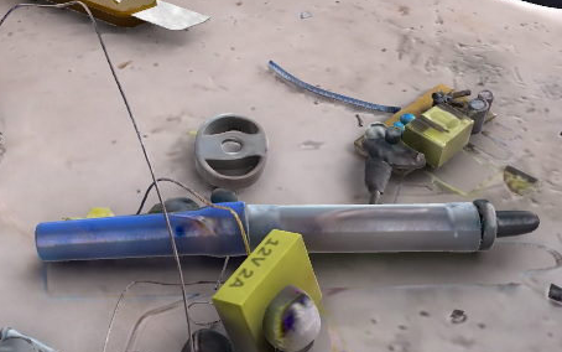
farther target (the small circuit board at column 405, row 133, the yellow transformer at column 285, row 290) = the small circuit board
measured depth of the point at column 264, row 289 = 0.229 m
the point at column 123, row 11 farther than the point at column 415, row 158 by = 0.064 m
the small circuit board at column 405, row 133–the point at column 123, row 11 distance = 0.153 m
the point at column 452, row 104 range from camera = 0.330 m
the point at column 446, row 242 depth from viewpoint = 0.267 m
spatial distance the yellow transformer at column 285, row 290 to the point at column 381, row 190 = 0.074 m
the point at column 381, row 190 distance from lens = 0.292 m
